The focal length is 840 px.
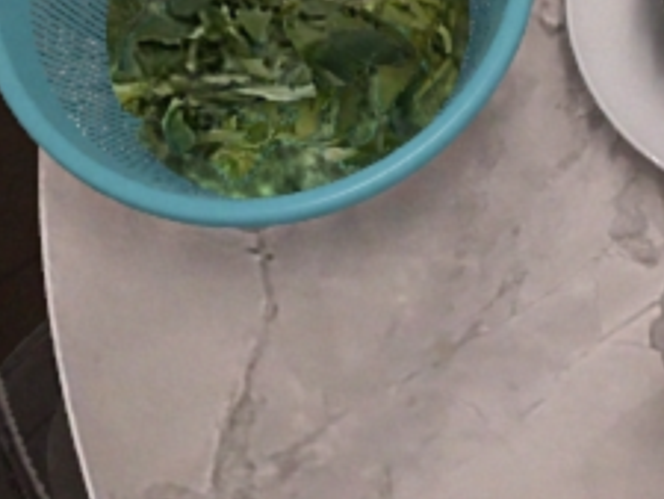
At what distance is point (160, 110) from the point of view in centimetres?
46.5

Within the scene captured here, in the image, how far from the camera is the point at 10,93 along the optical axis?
399 mm

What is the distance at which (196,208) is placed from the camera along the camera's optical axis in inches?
14.63

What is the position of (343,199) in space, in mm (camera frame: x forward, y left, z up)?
(363, -6, 21)

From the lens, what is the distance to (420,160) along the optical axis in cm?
36.3

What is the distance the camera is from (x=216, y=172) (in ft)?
1.483

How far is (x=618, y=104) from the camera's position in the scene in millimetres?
427

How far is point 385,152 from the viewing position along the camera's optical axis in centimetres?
44.3

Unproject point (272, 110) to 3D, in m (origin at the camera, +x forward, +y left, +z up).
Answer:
(0.450, 0.030, 0.073)

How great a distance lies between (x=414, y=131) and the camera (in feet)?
1.459

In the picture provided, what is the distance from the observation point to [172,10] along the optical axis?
0.448 metres
